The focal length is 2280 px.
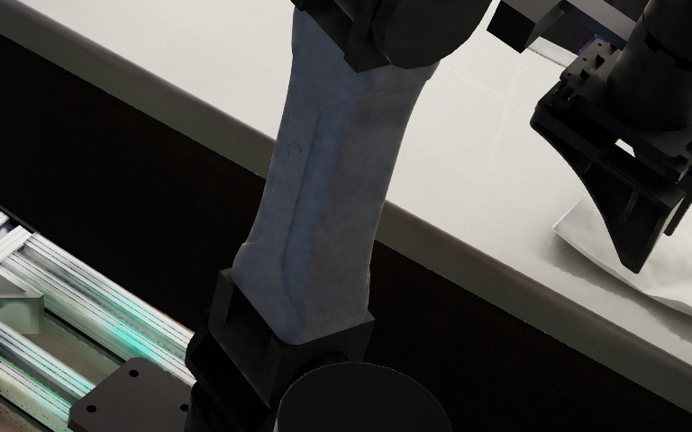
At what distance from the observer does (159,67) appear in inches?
59.87

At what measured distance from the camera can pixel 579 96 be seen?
133.7 centimetres

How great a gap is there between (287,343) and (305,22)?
0.19m

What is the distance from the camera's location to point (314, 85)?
44.96 inches

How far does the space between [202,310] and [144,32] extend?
21.6cm

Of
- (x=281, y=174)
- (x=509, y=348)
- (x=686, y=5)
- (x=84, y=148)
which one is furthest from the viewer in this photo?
(x=84, y=148)

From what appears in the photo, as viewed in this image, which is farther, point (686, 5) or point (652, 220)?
point (652, 220)

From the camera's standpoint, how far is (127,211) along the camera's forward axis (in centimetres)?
162.3

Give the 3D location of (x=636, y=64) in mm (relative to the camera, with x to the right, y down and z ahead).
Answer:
(168, -88, 1318)

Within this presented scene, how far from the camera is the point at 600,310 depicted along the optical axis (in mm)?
1422

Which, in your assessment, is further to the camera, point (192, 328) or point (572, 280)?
point (192, 328)

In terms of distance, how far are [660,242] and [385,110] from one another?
0.36 metres

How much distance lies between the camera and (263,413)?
1.29 metres

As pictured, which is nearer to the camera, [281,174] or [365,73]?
[365,73]

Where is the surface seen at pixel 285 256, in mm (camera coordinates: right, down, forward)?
(-32, 21, 1211)

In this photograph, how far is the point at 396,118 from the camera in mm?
1161

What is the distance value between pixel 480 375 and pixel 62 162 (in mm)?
346

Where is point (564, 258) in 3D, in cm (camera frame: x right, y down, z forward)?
(13.9, 2.7, 145.1)

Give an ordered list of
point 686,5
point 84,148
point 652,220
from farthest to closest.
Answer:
point 84,148, point 652,220, point 686,5

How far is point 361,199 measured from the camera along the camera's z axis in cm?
119.4

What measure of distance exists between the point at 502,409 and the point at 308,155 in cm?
40.8

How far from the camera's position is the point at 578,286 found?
143.4 centimetres

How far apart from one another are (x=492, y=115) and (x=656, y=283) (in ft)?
0.59
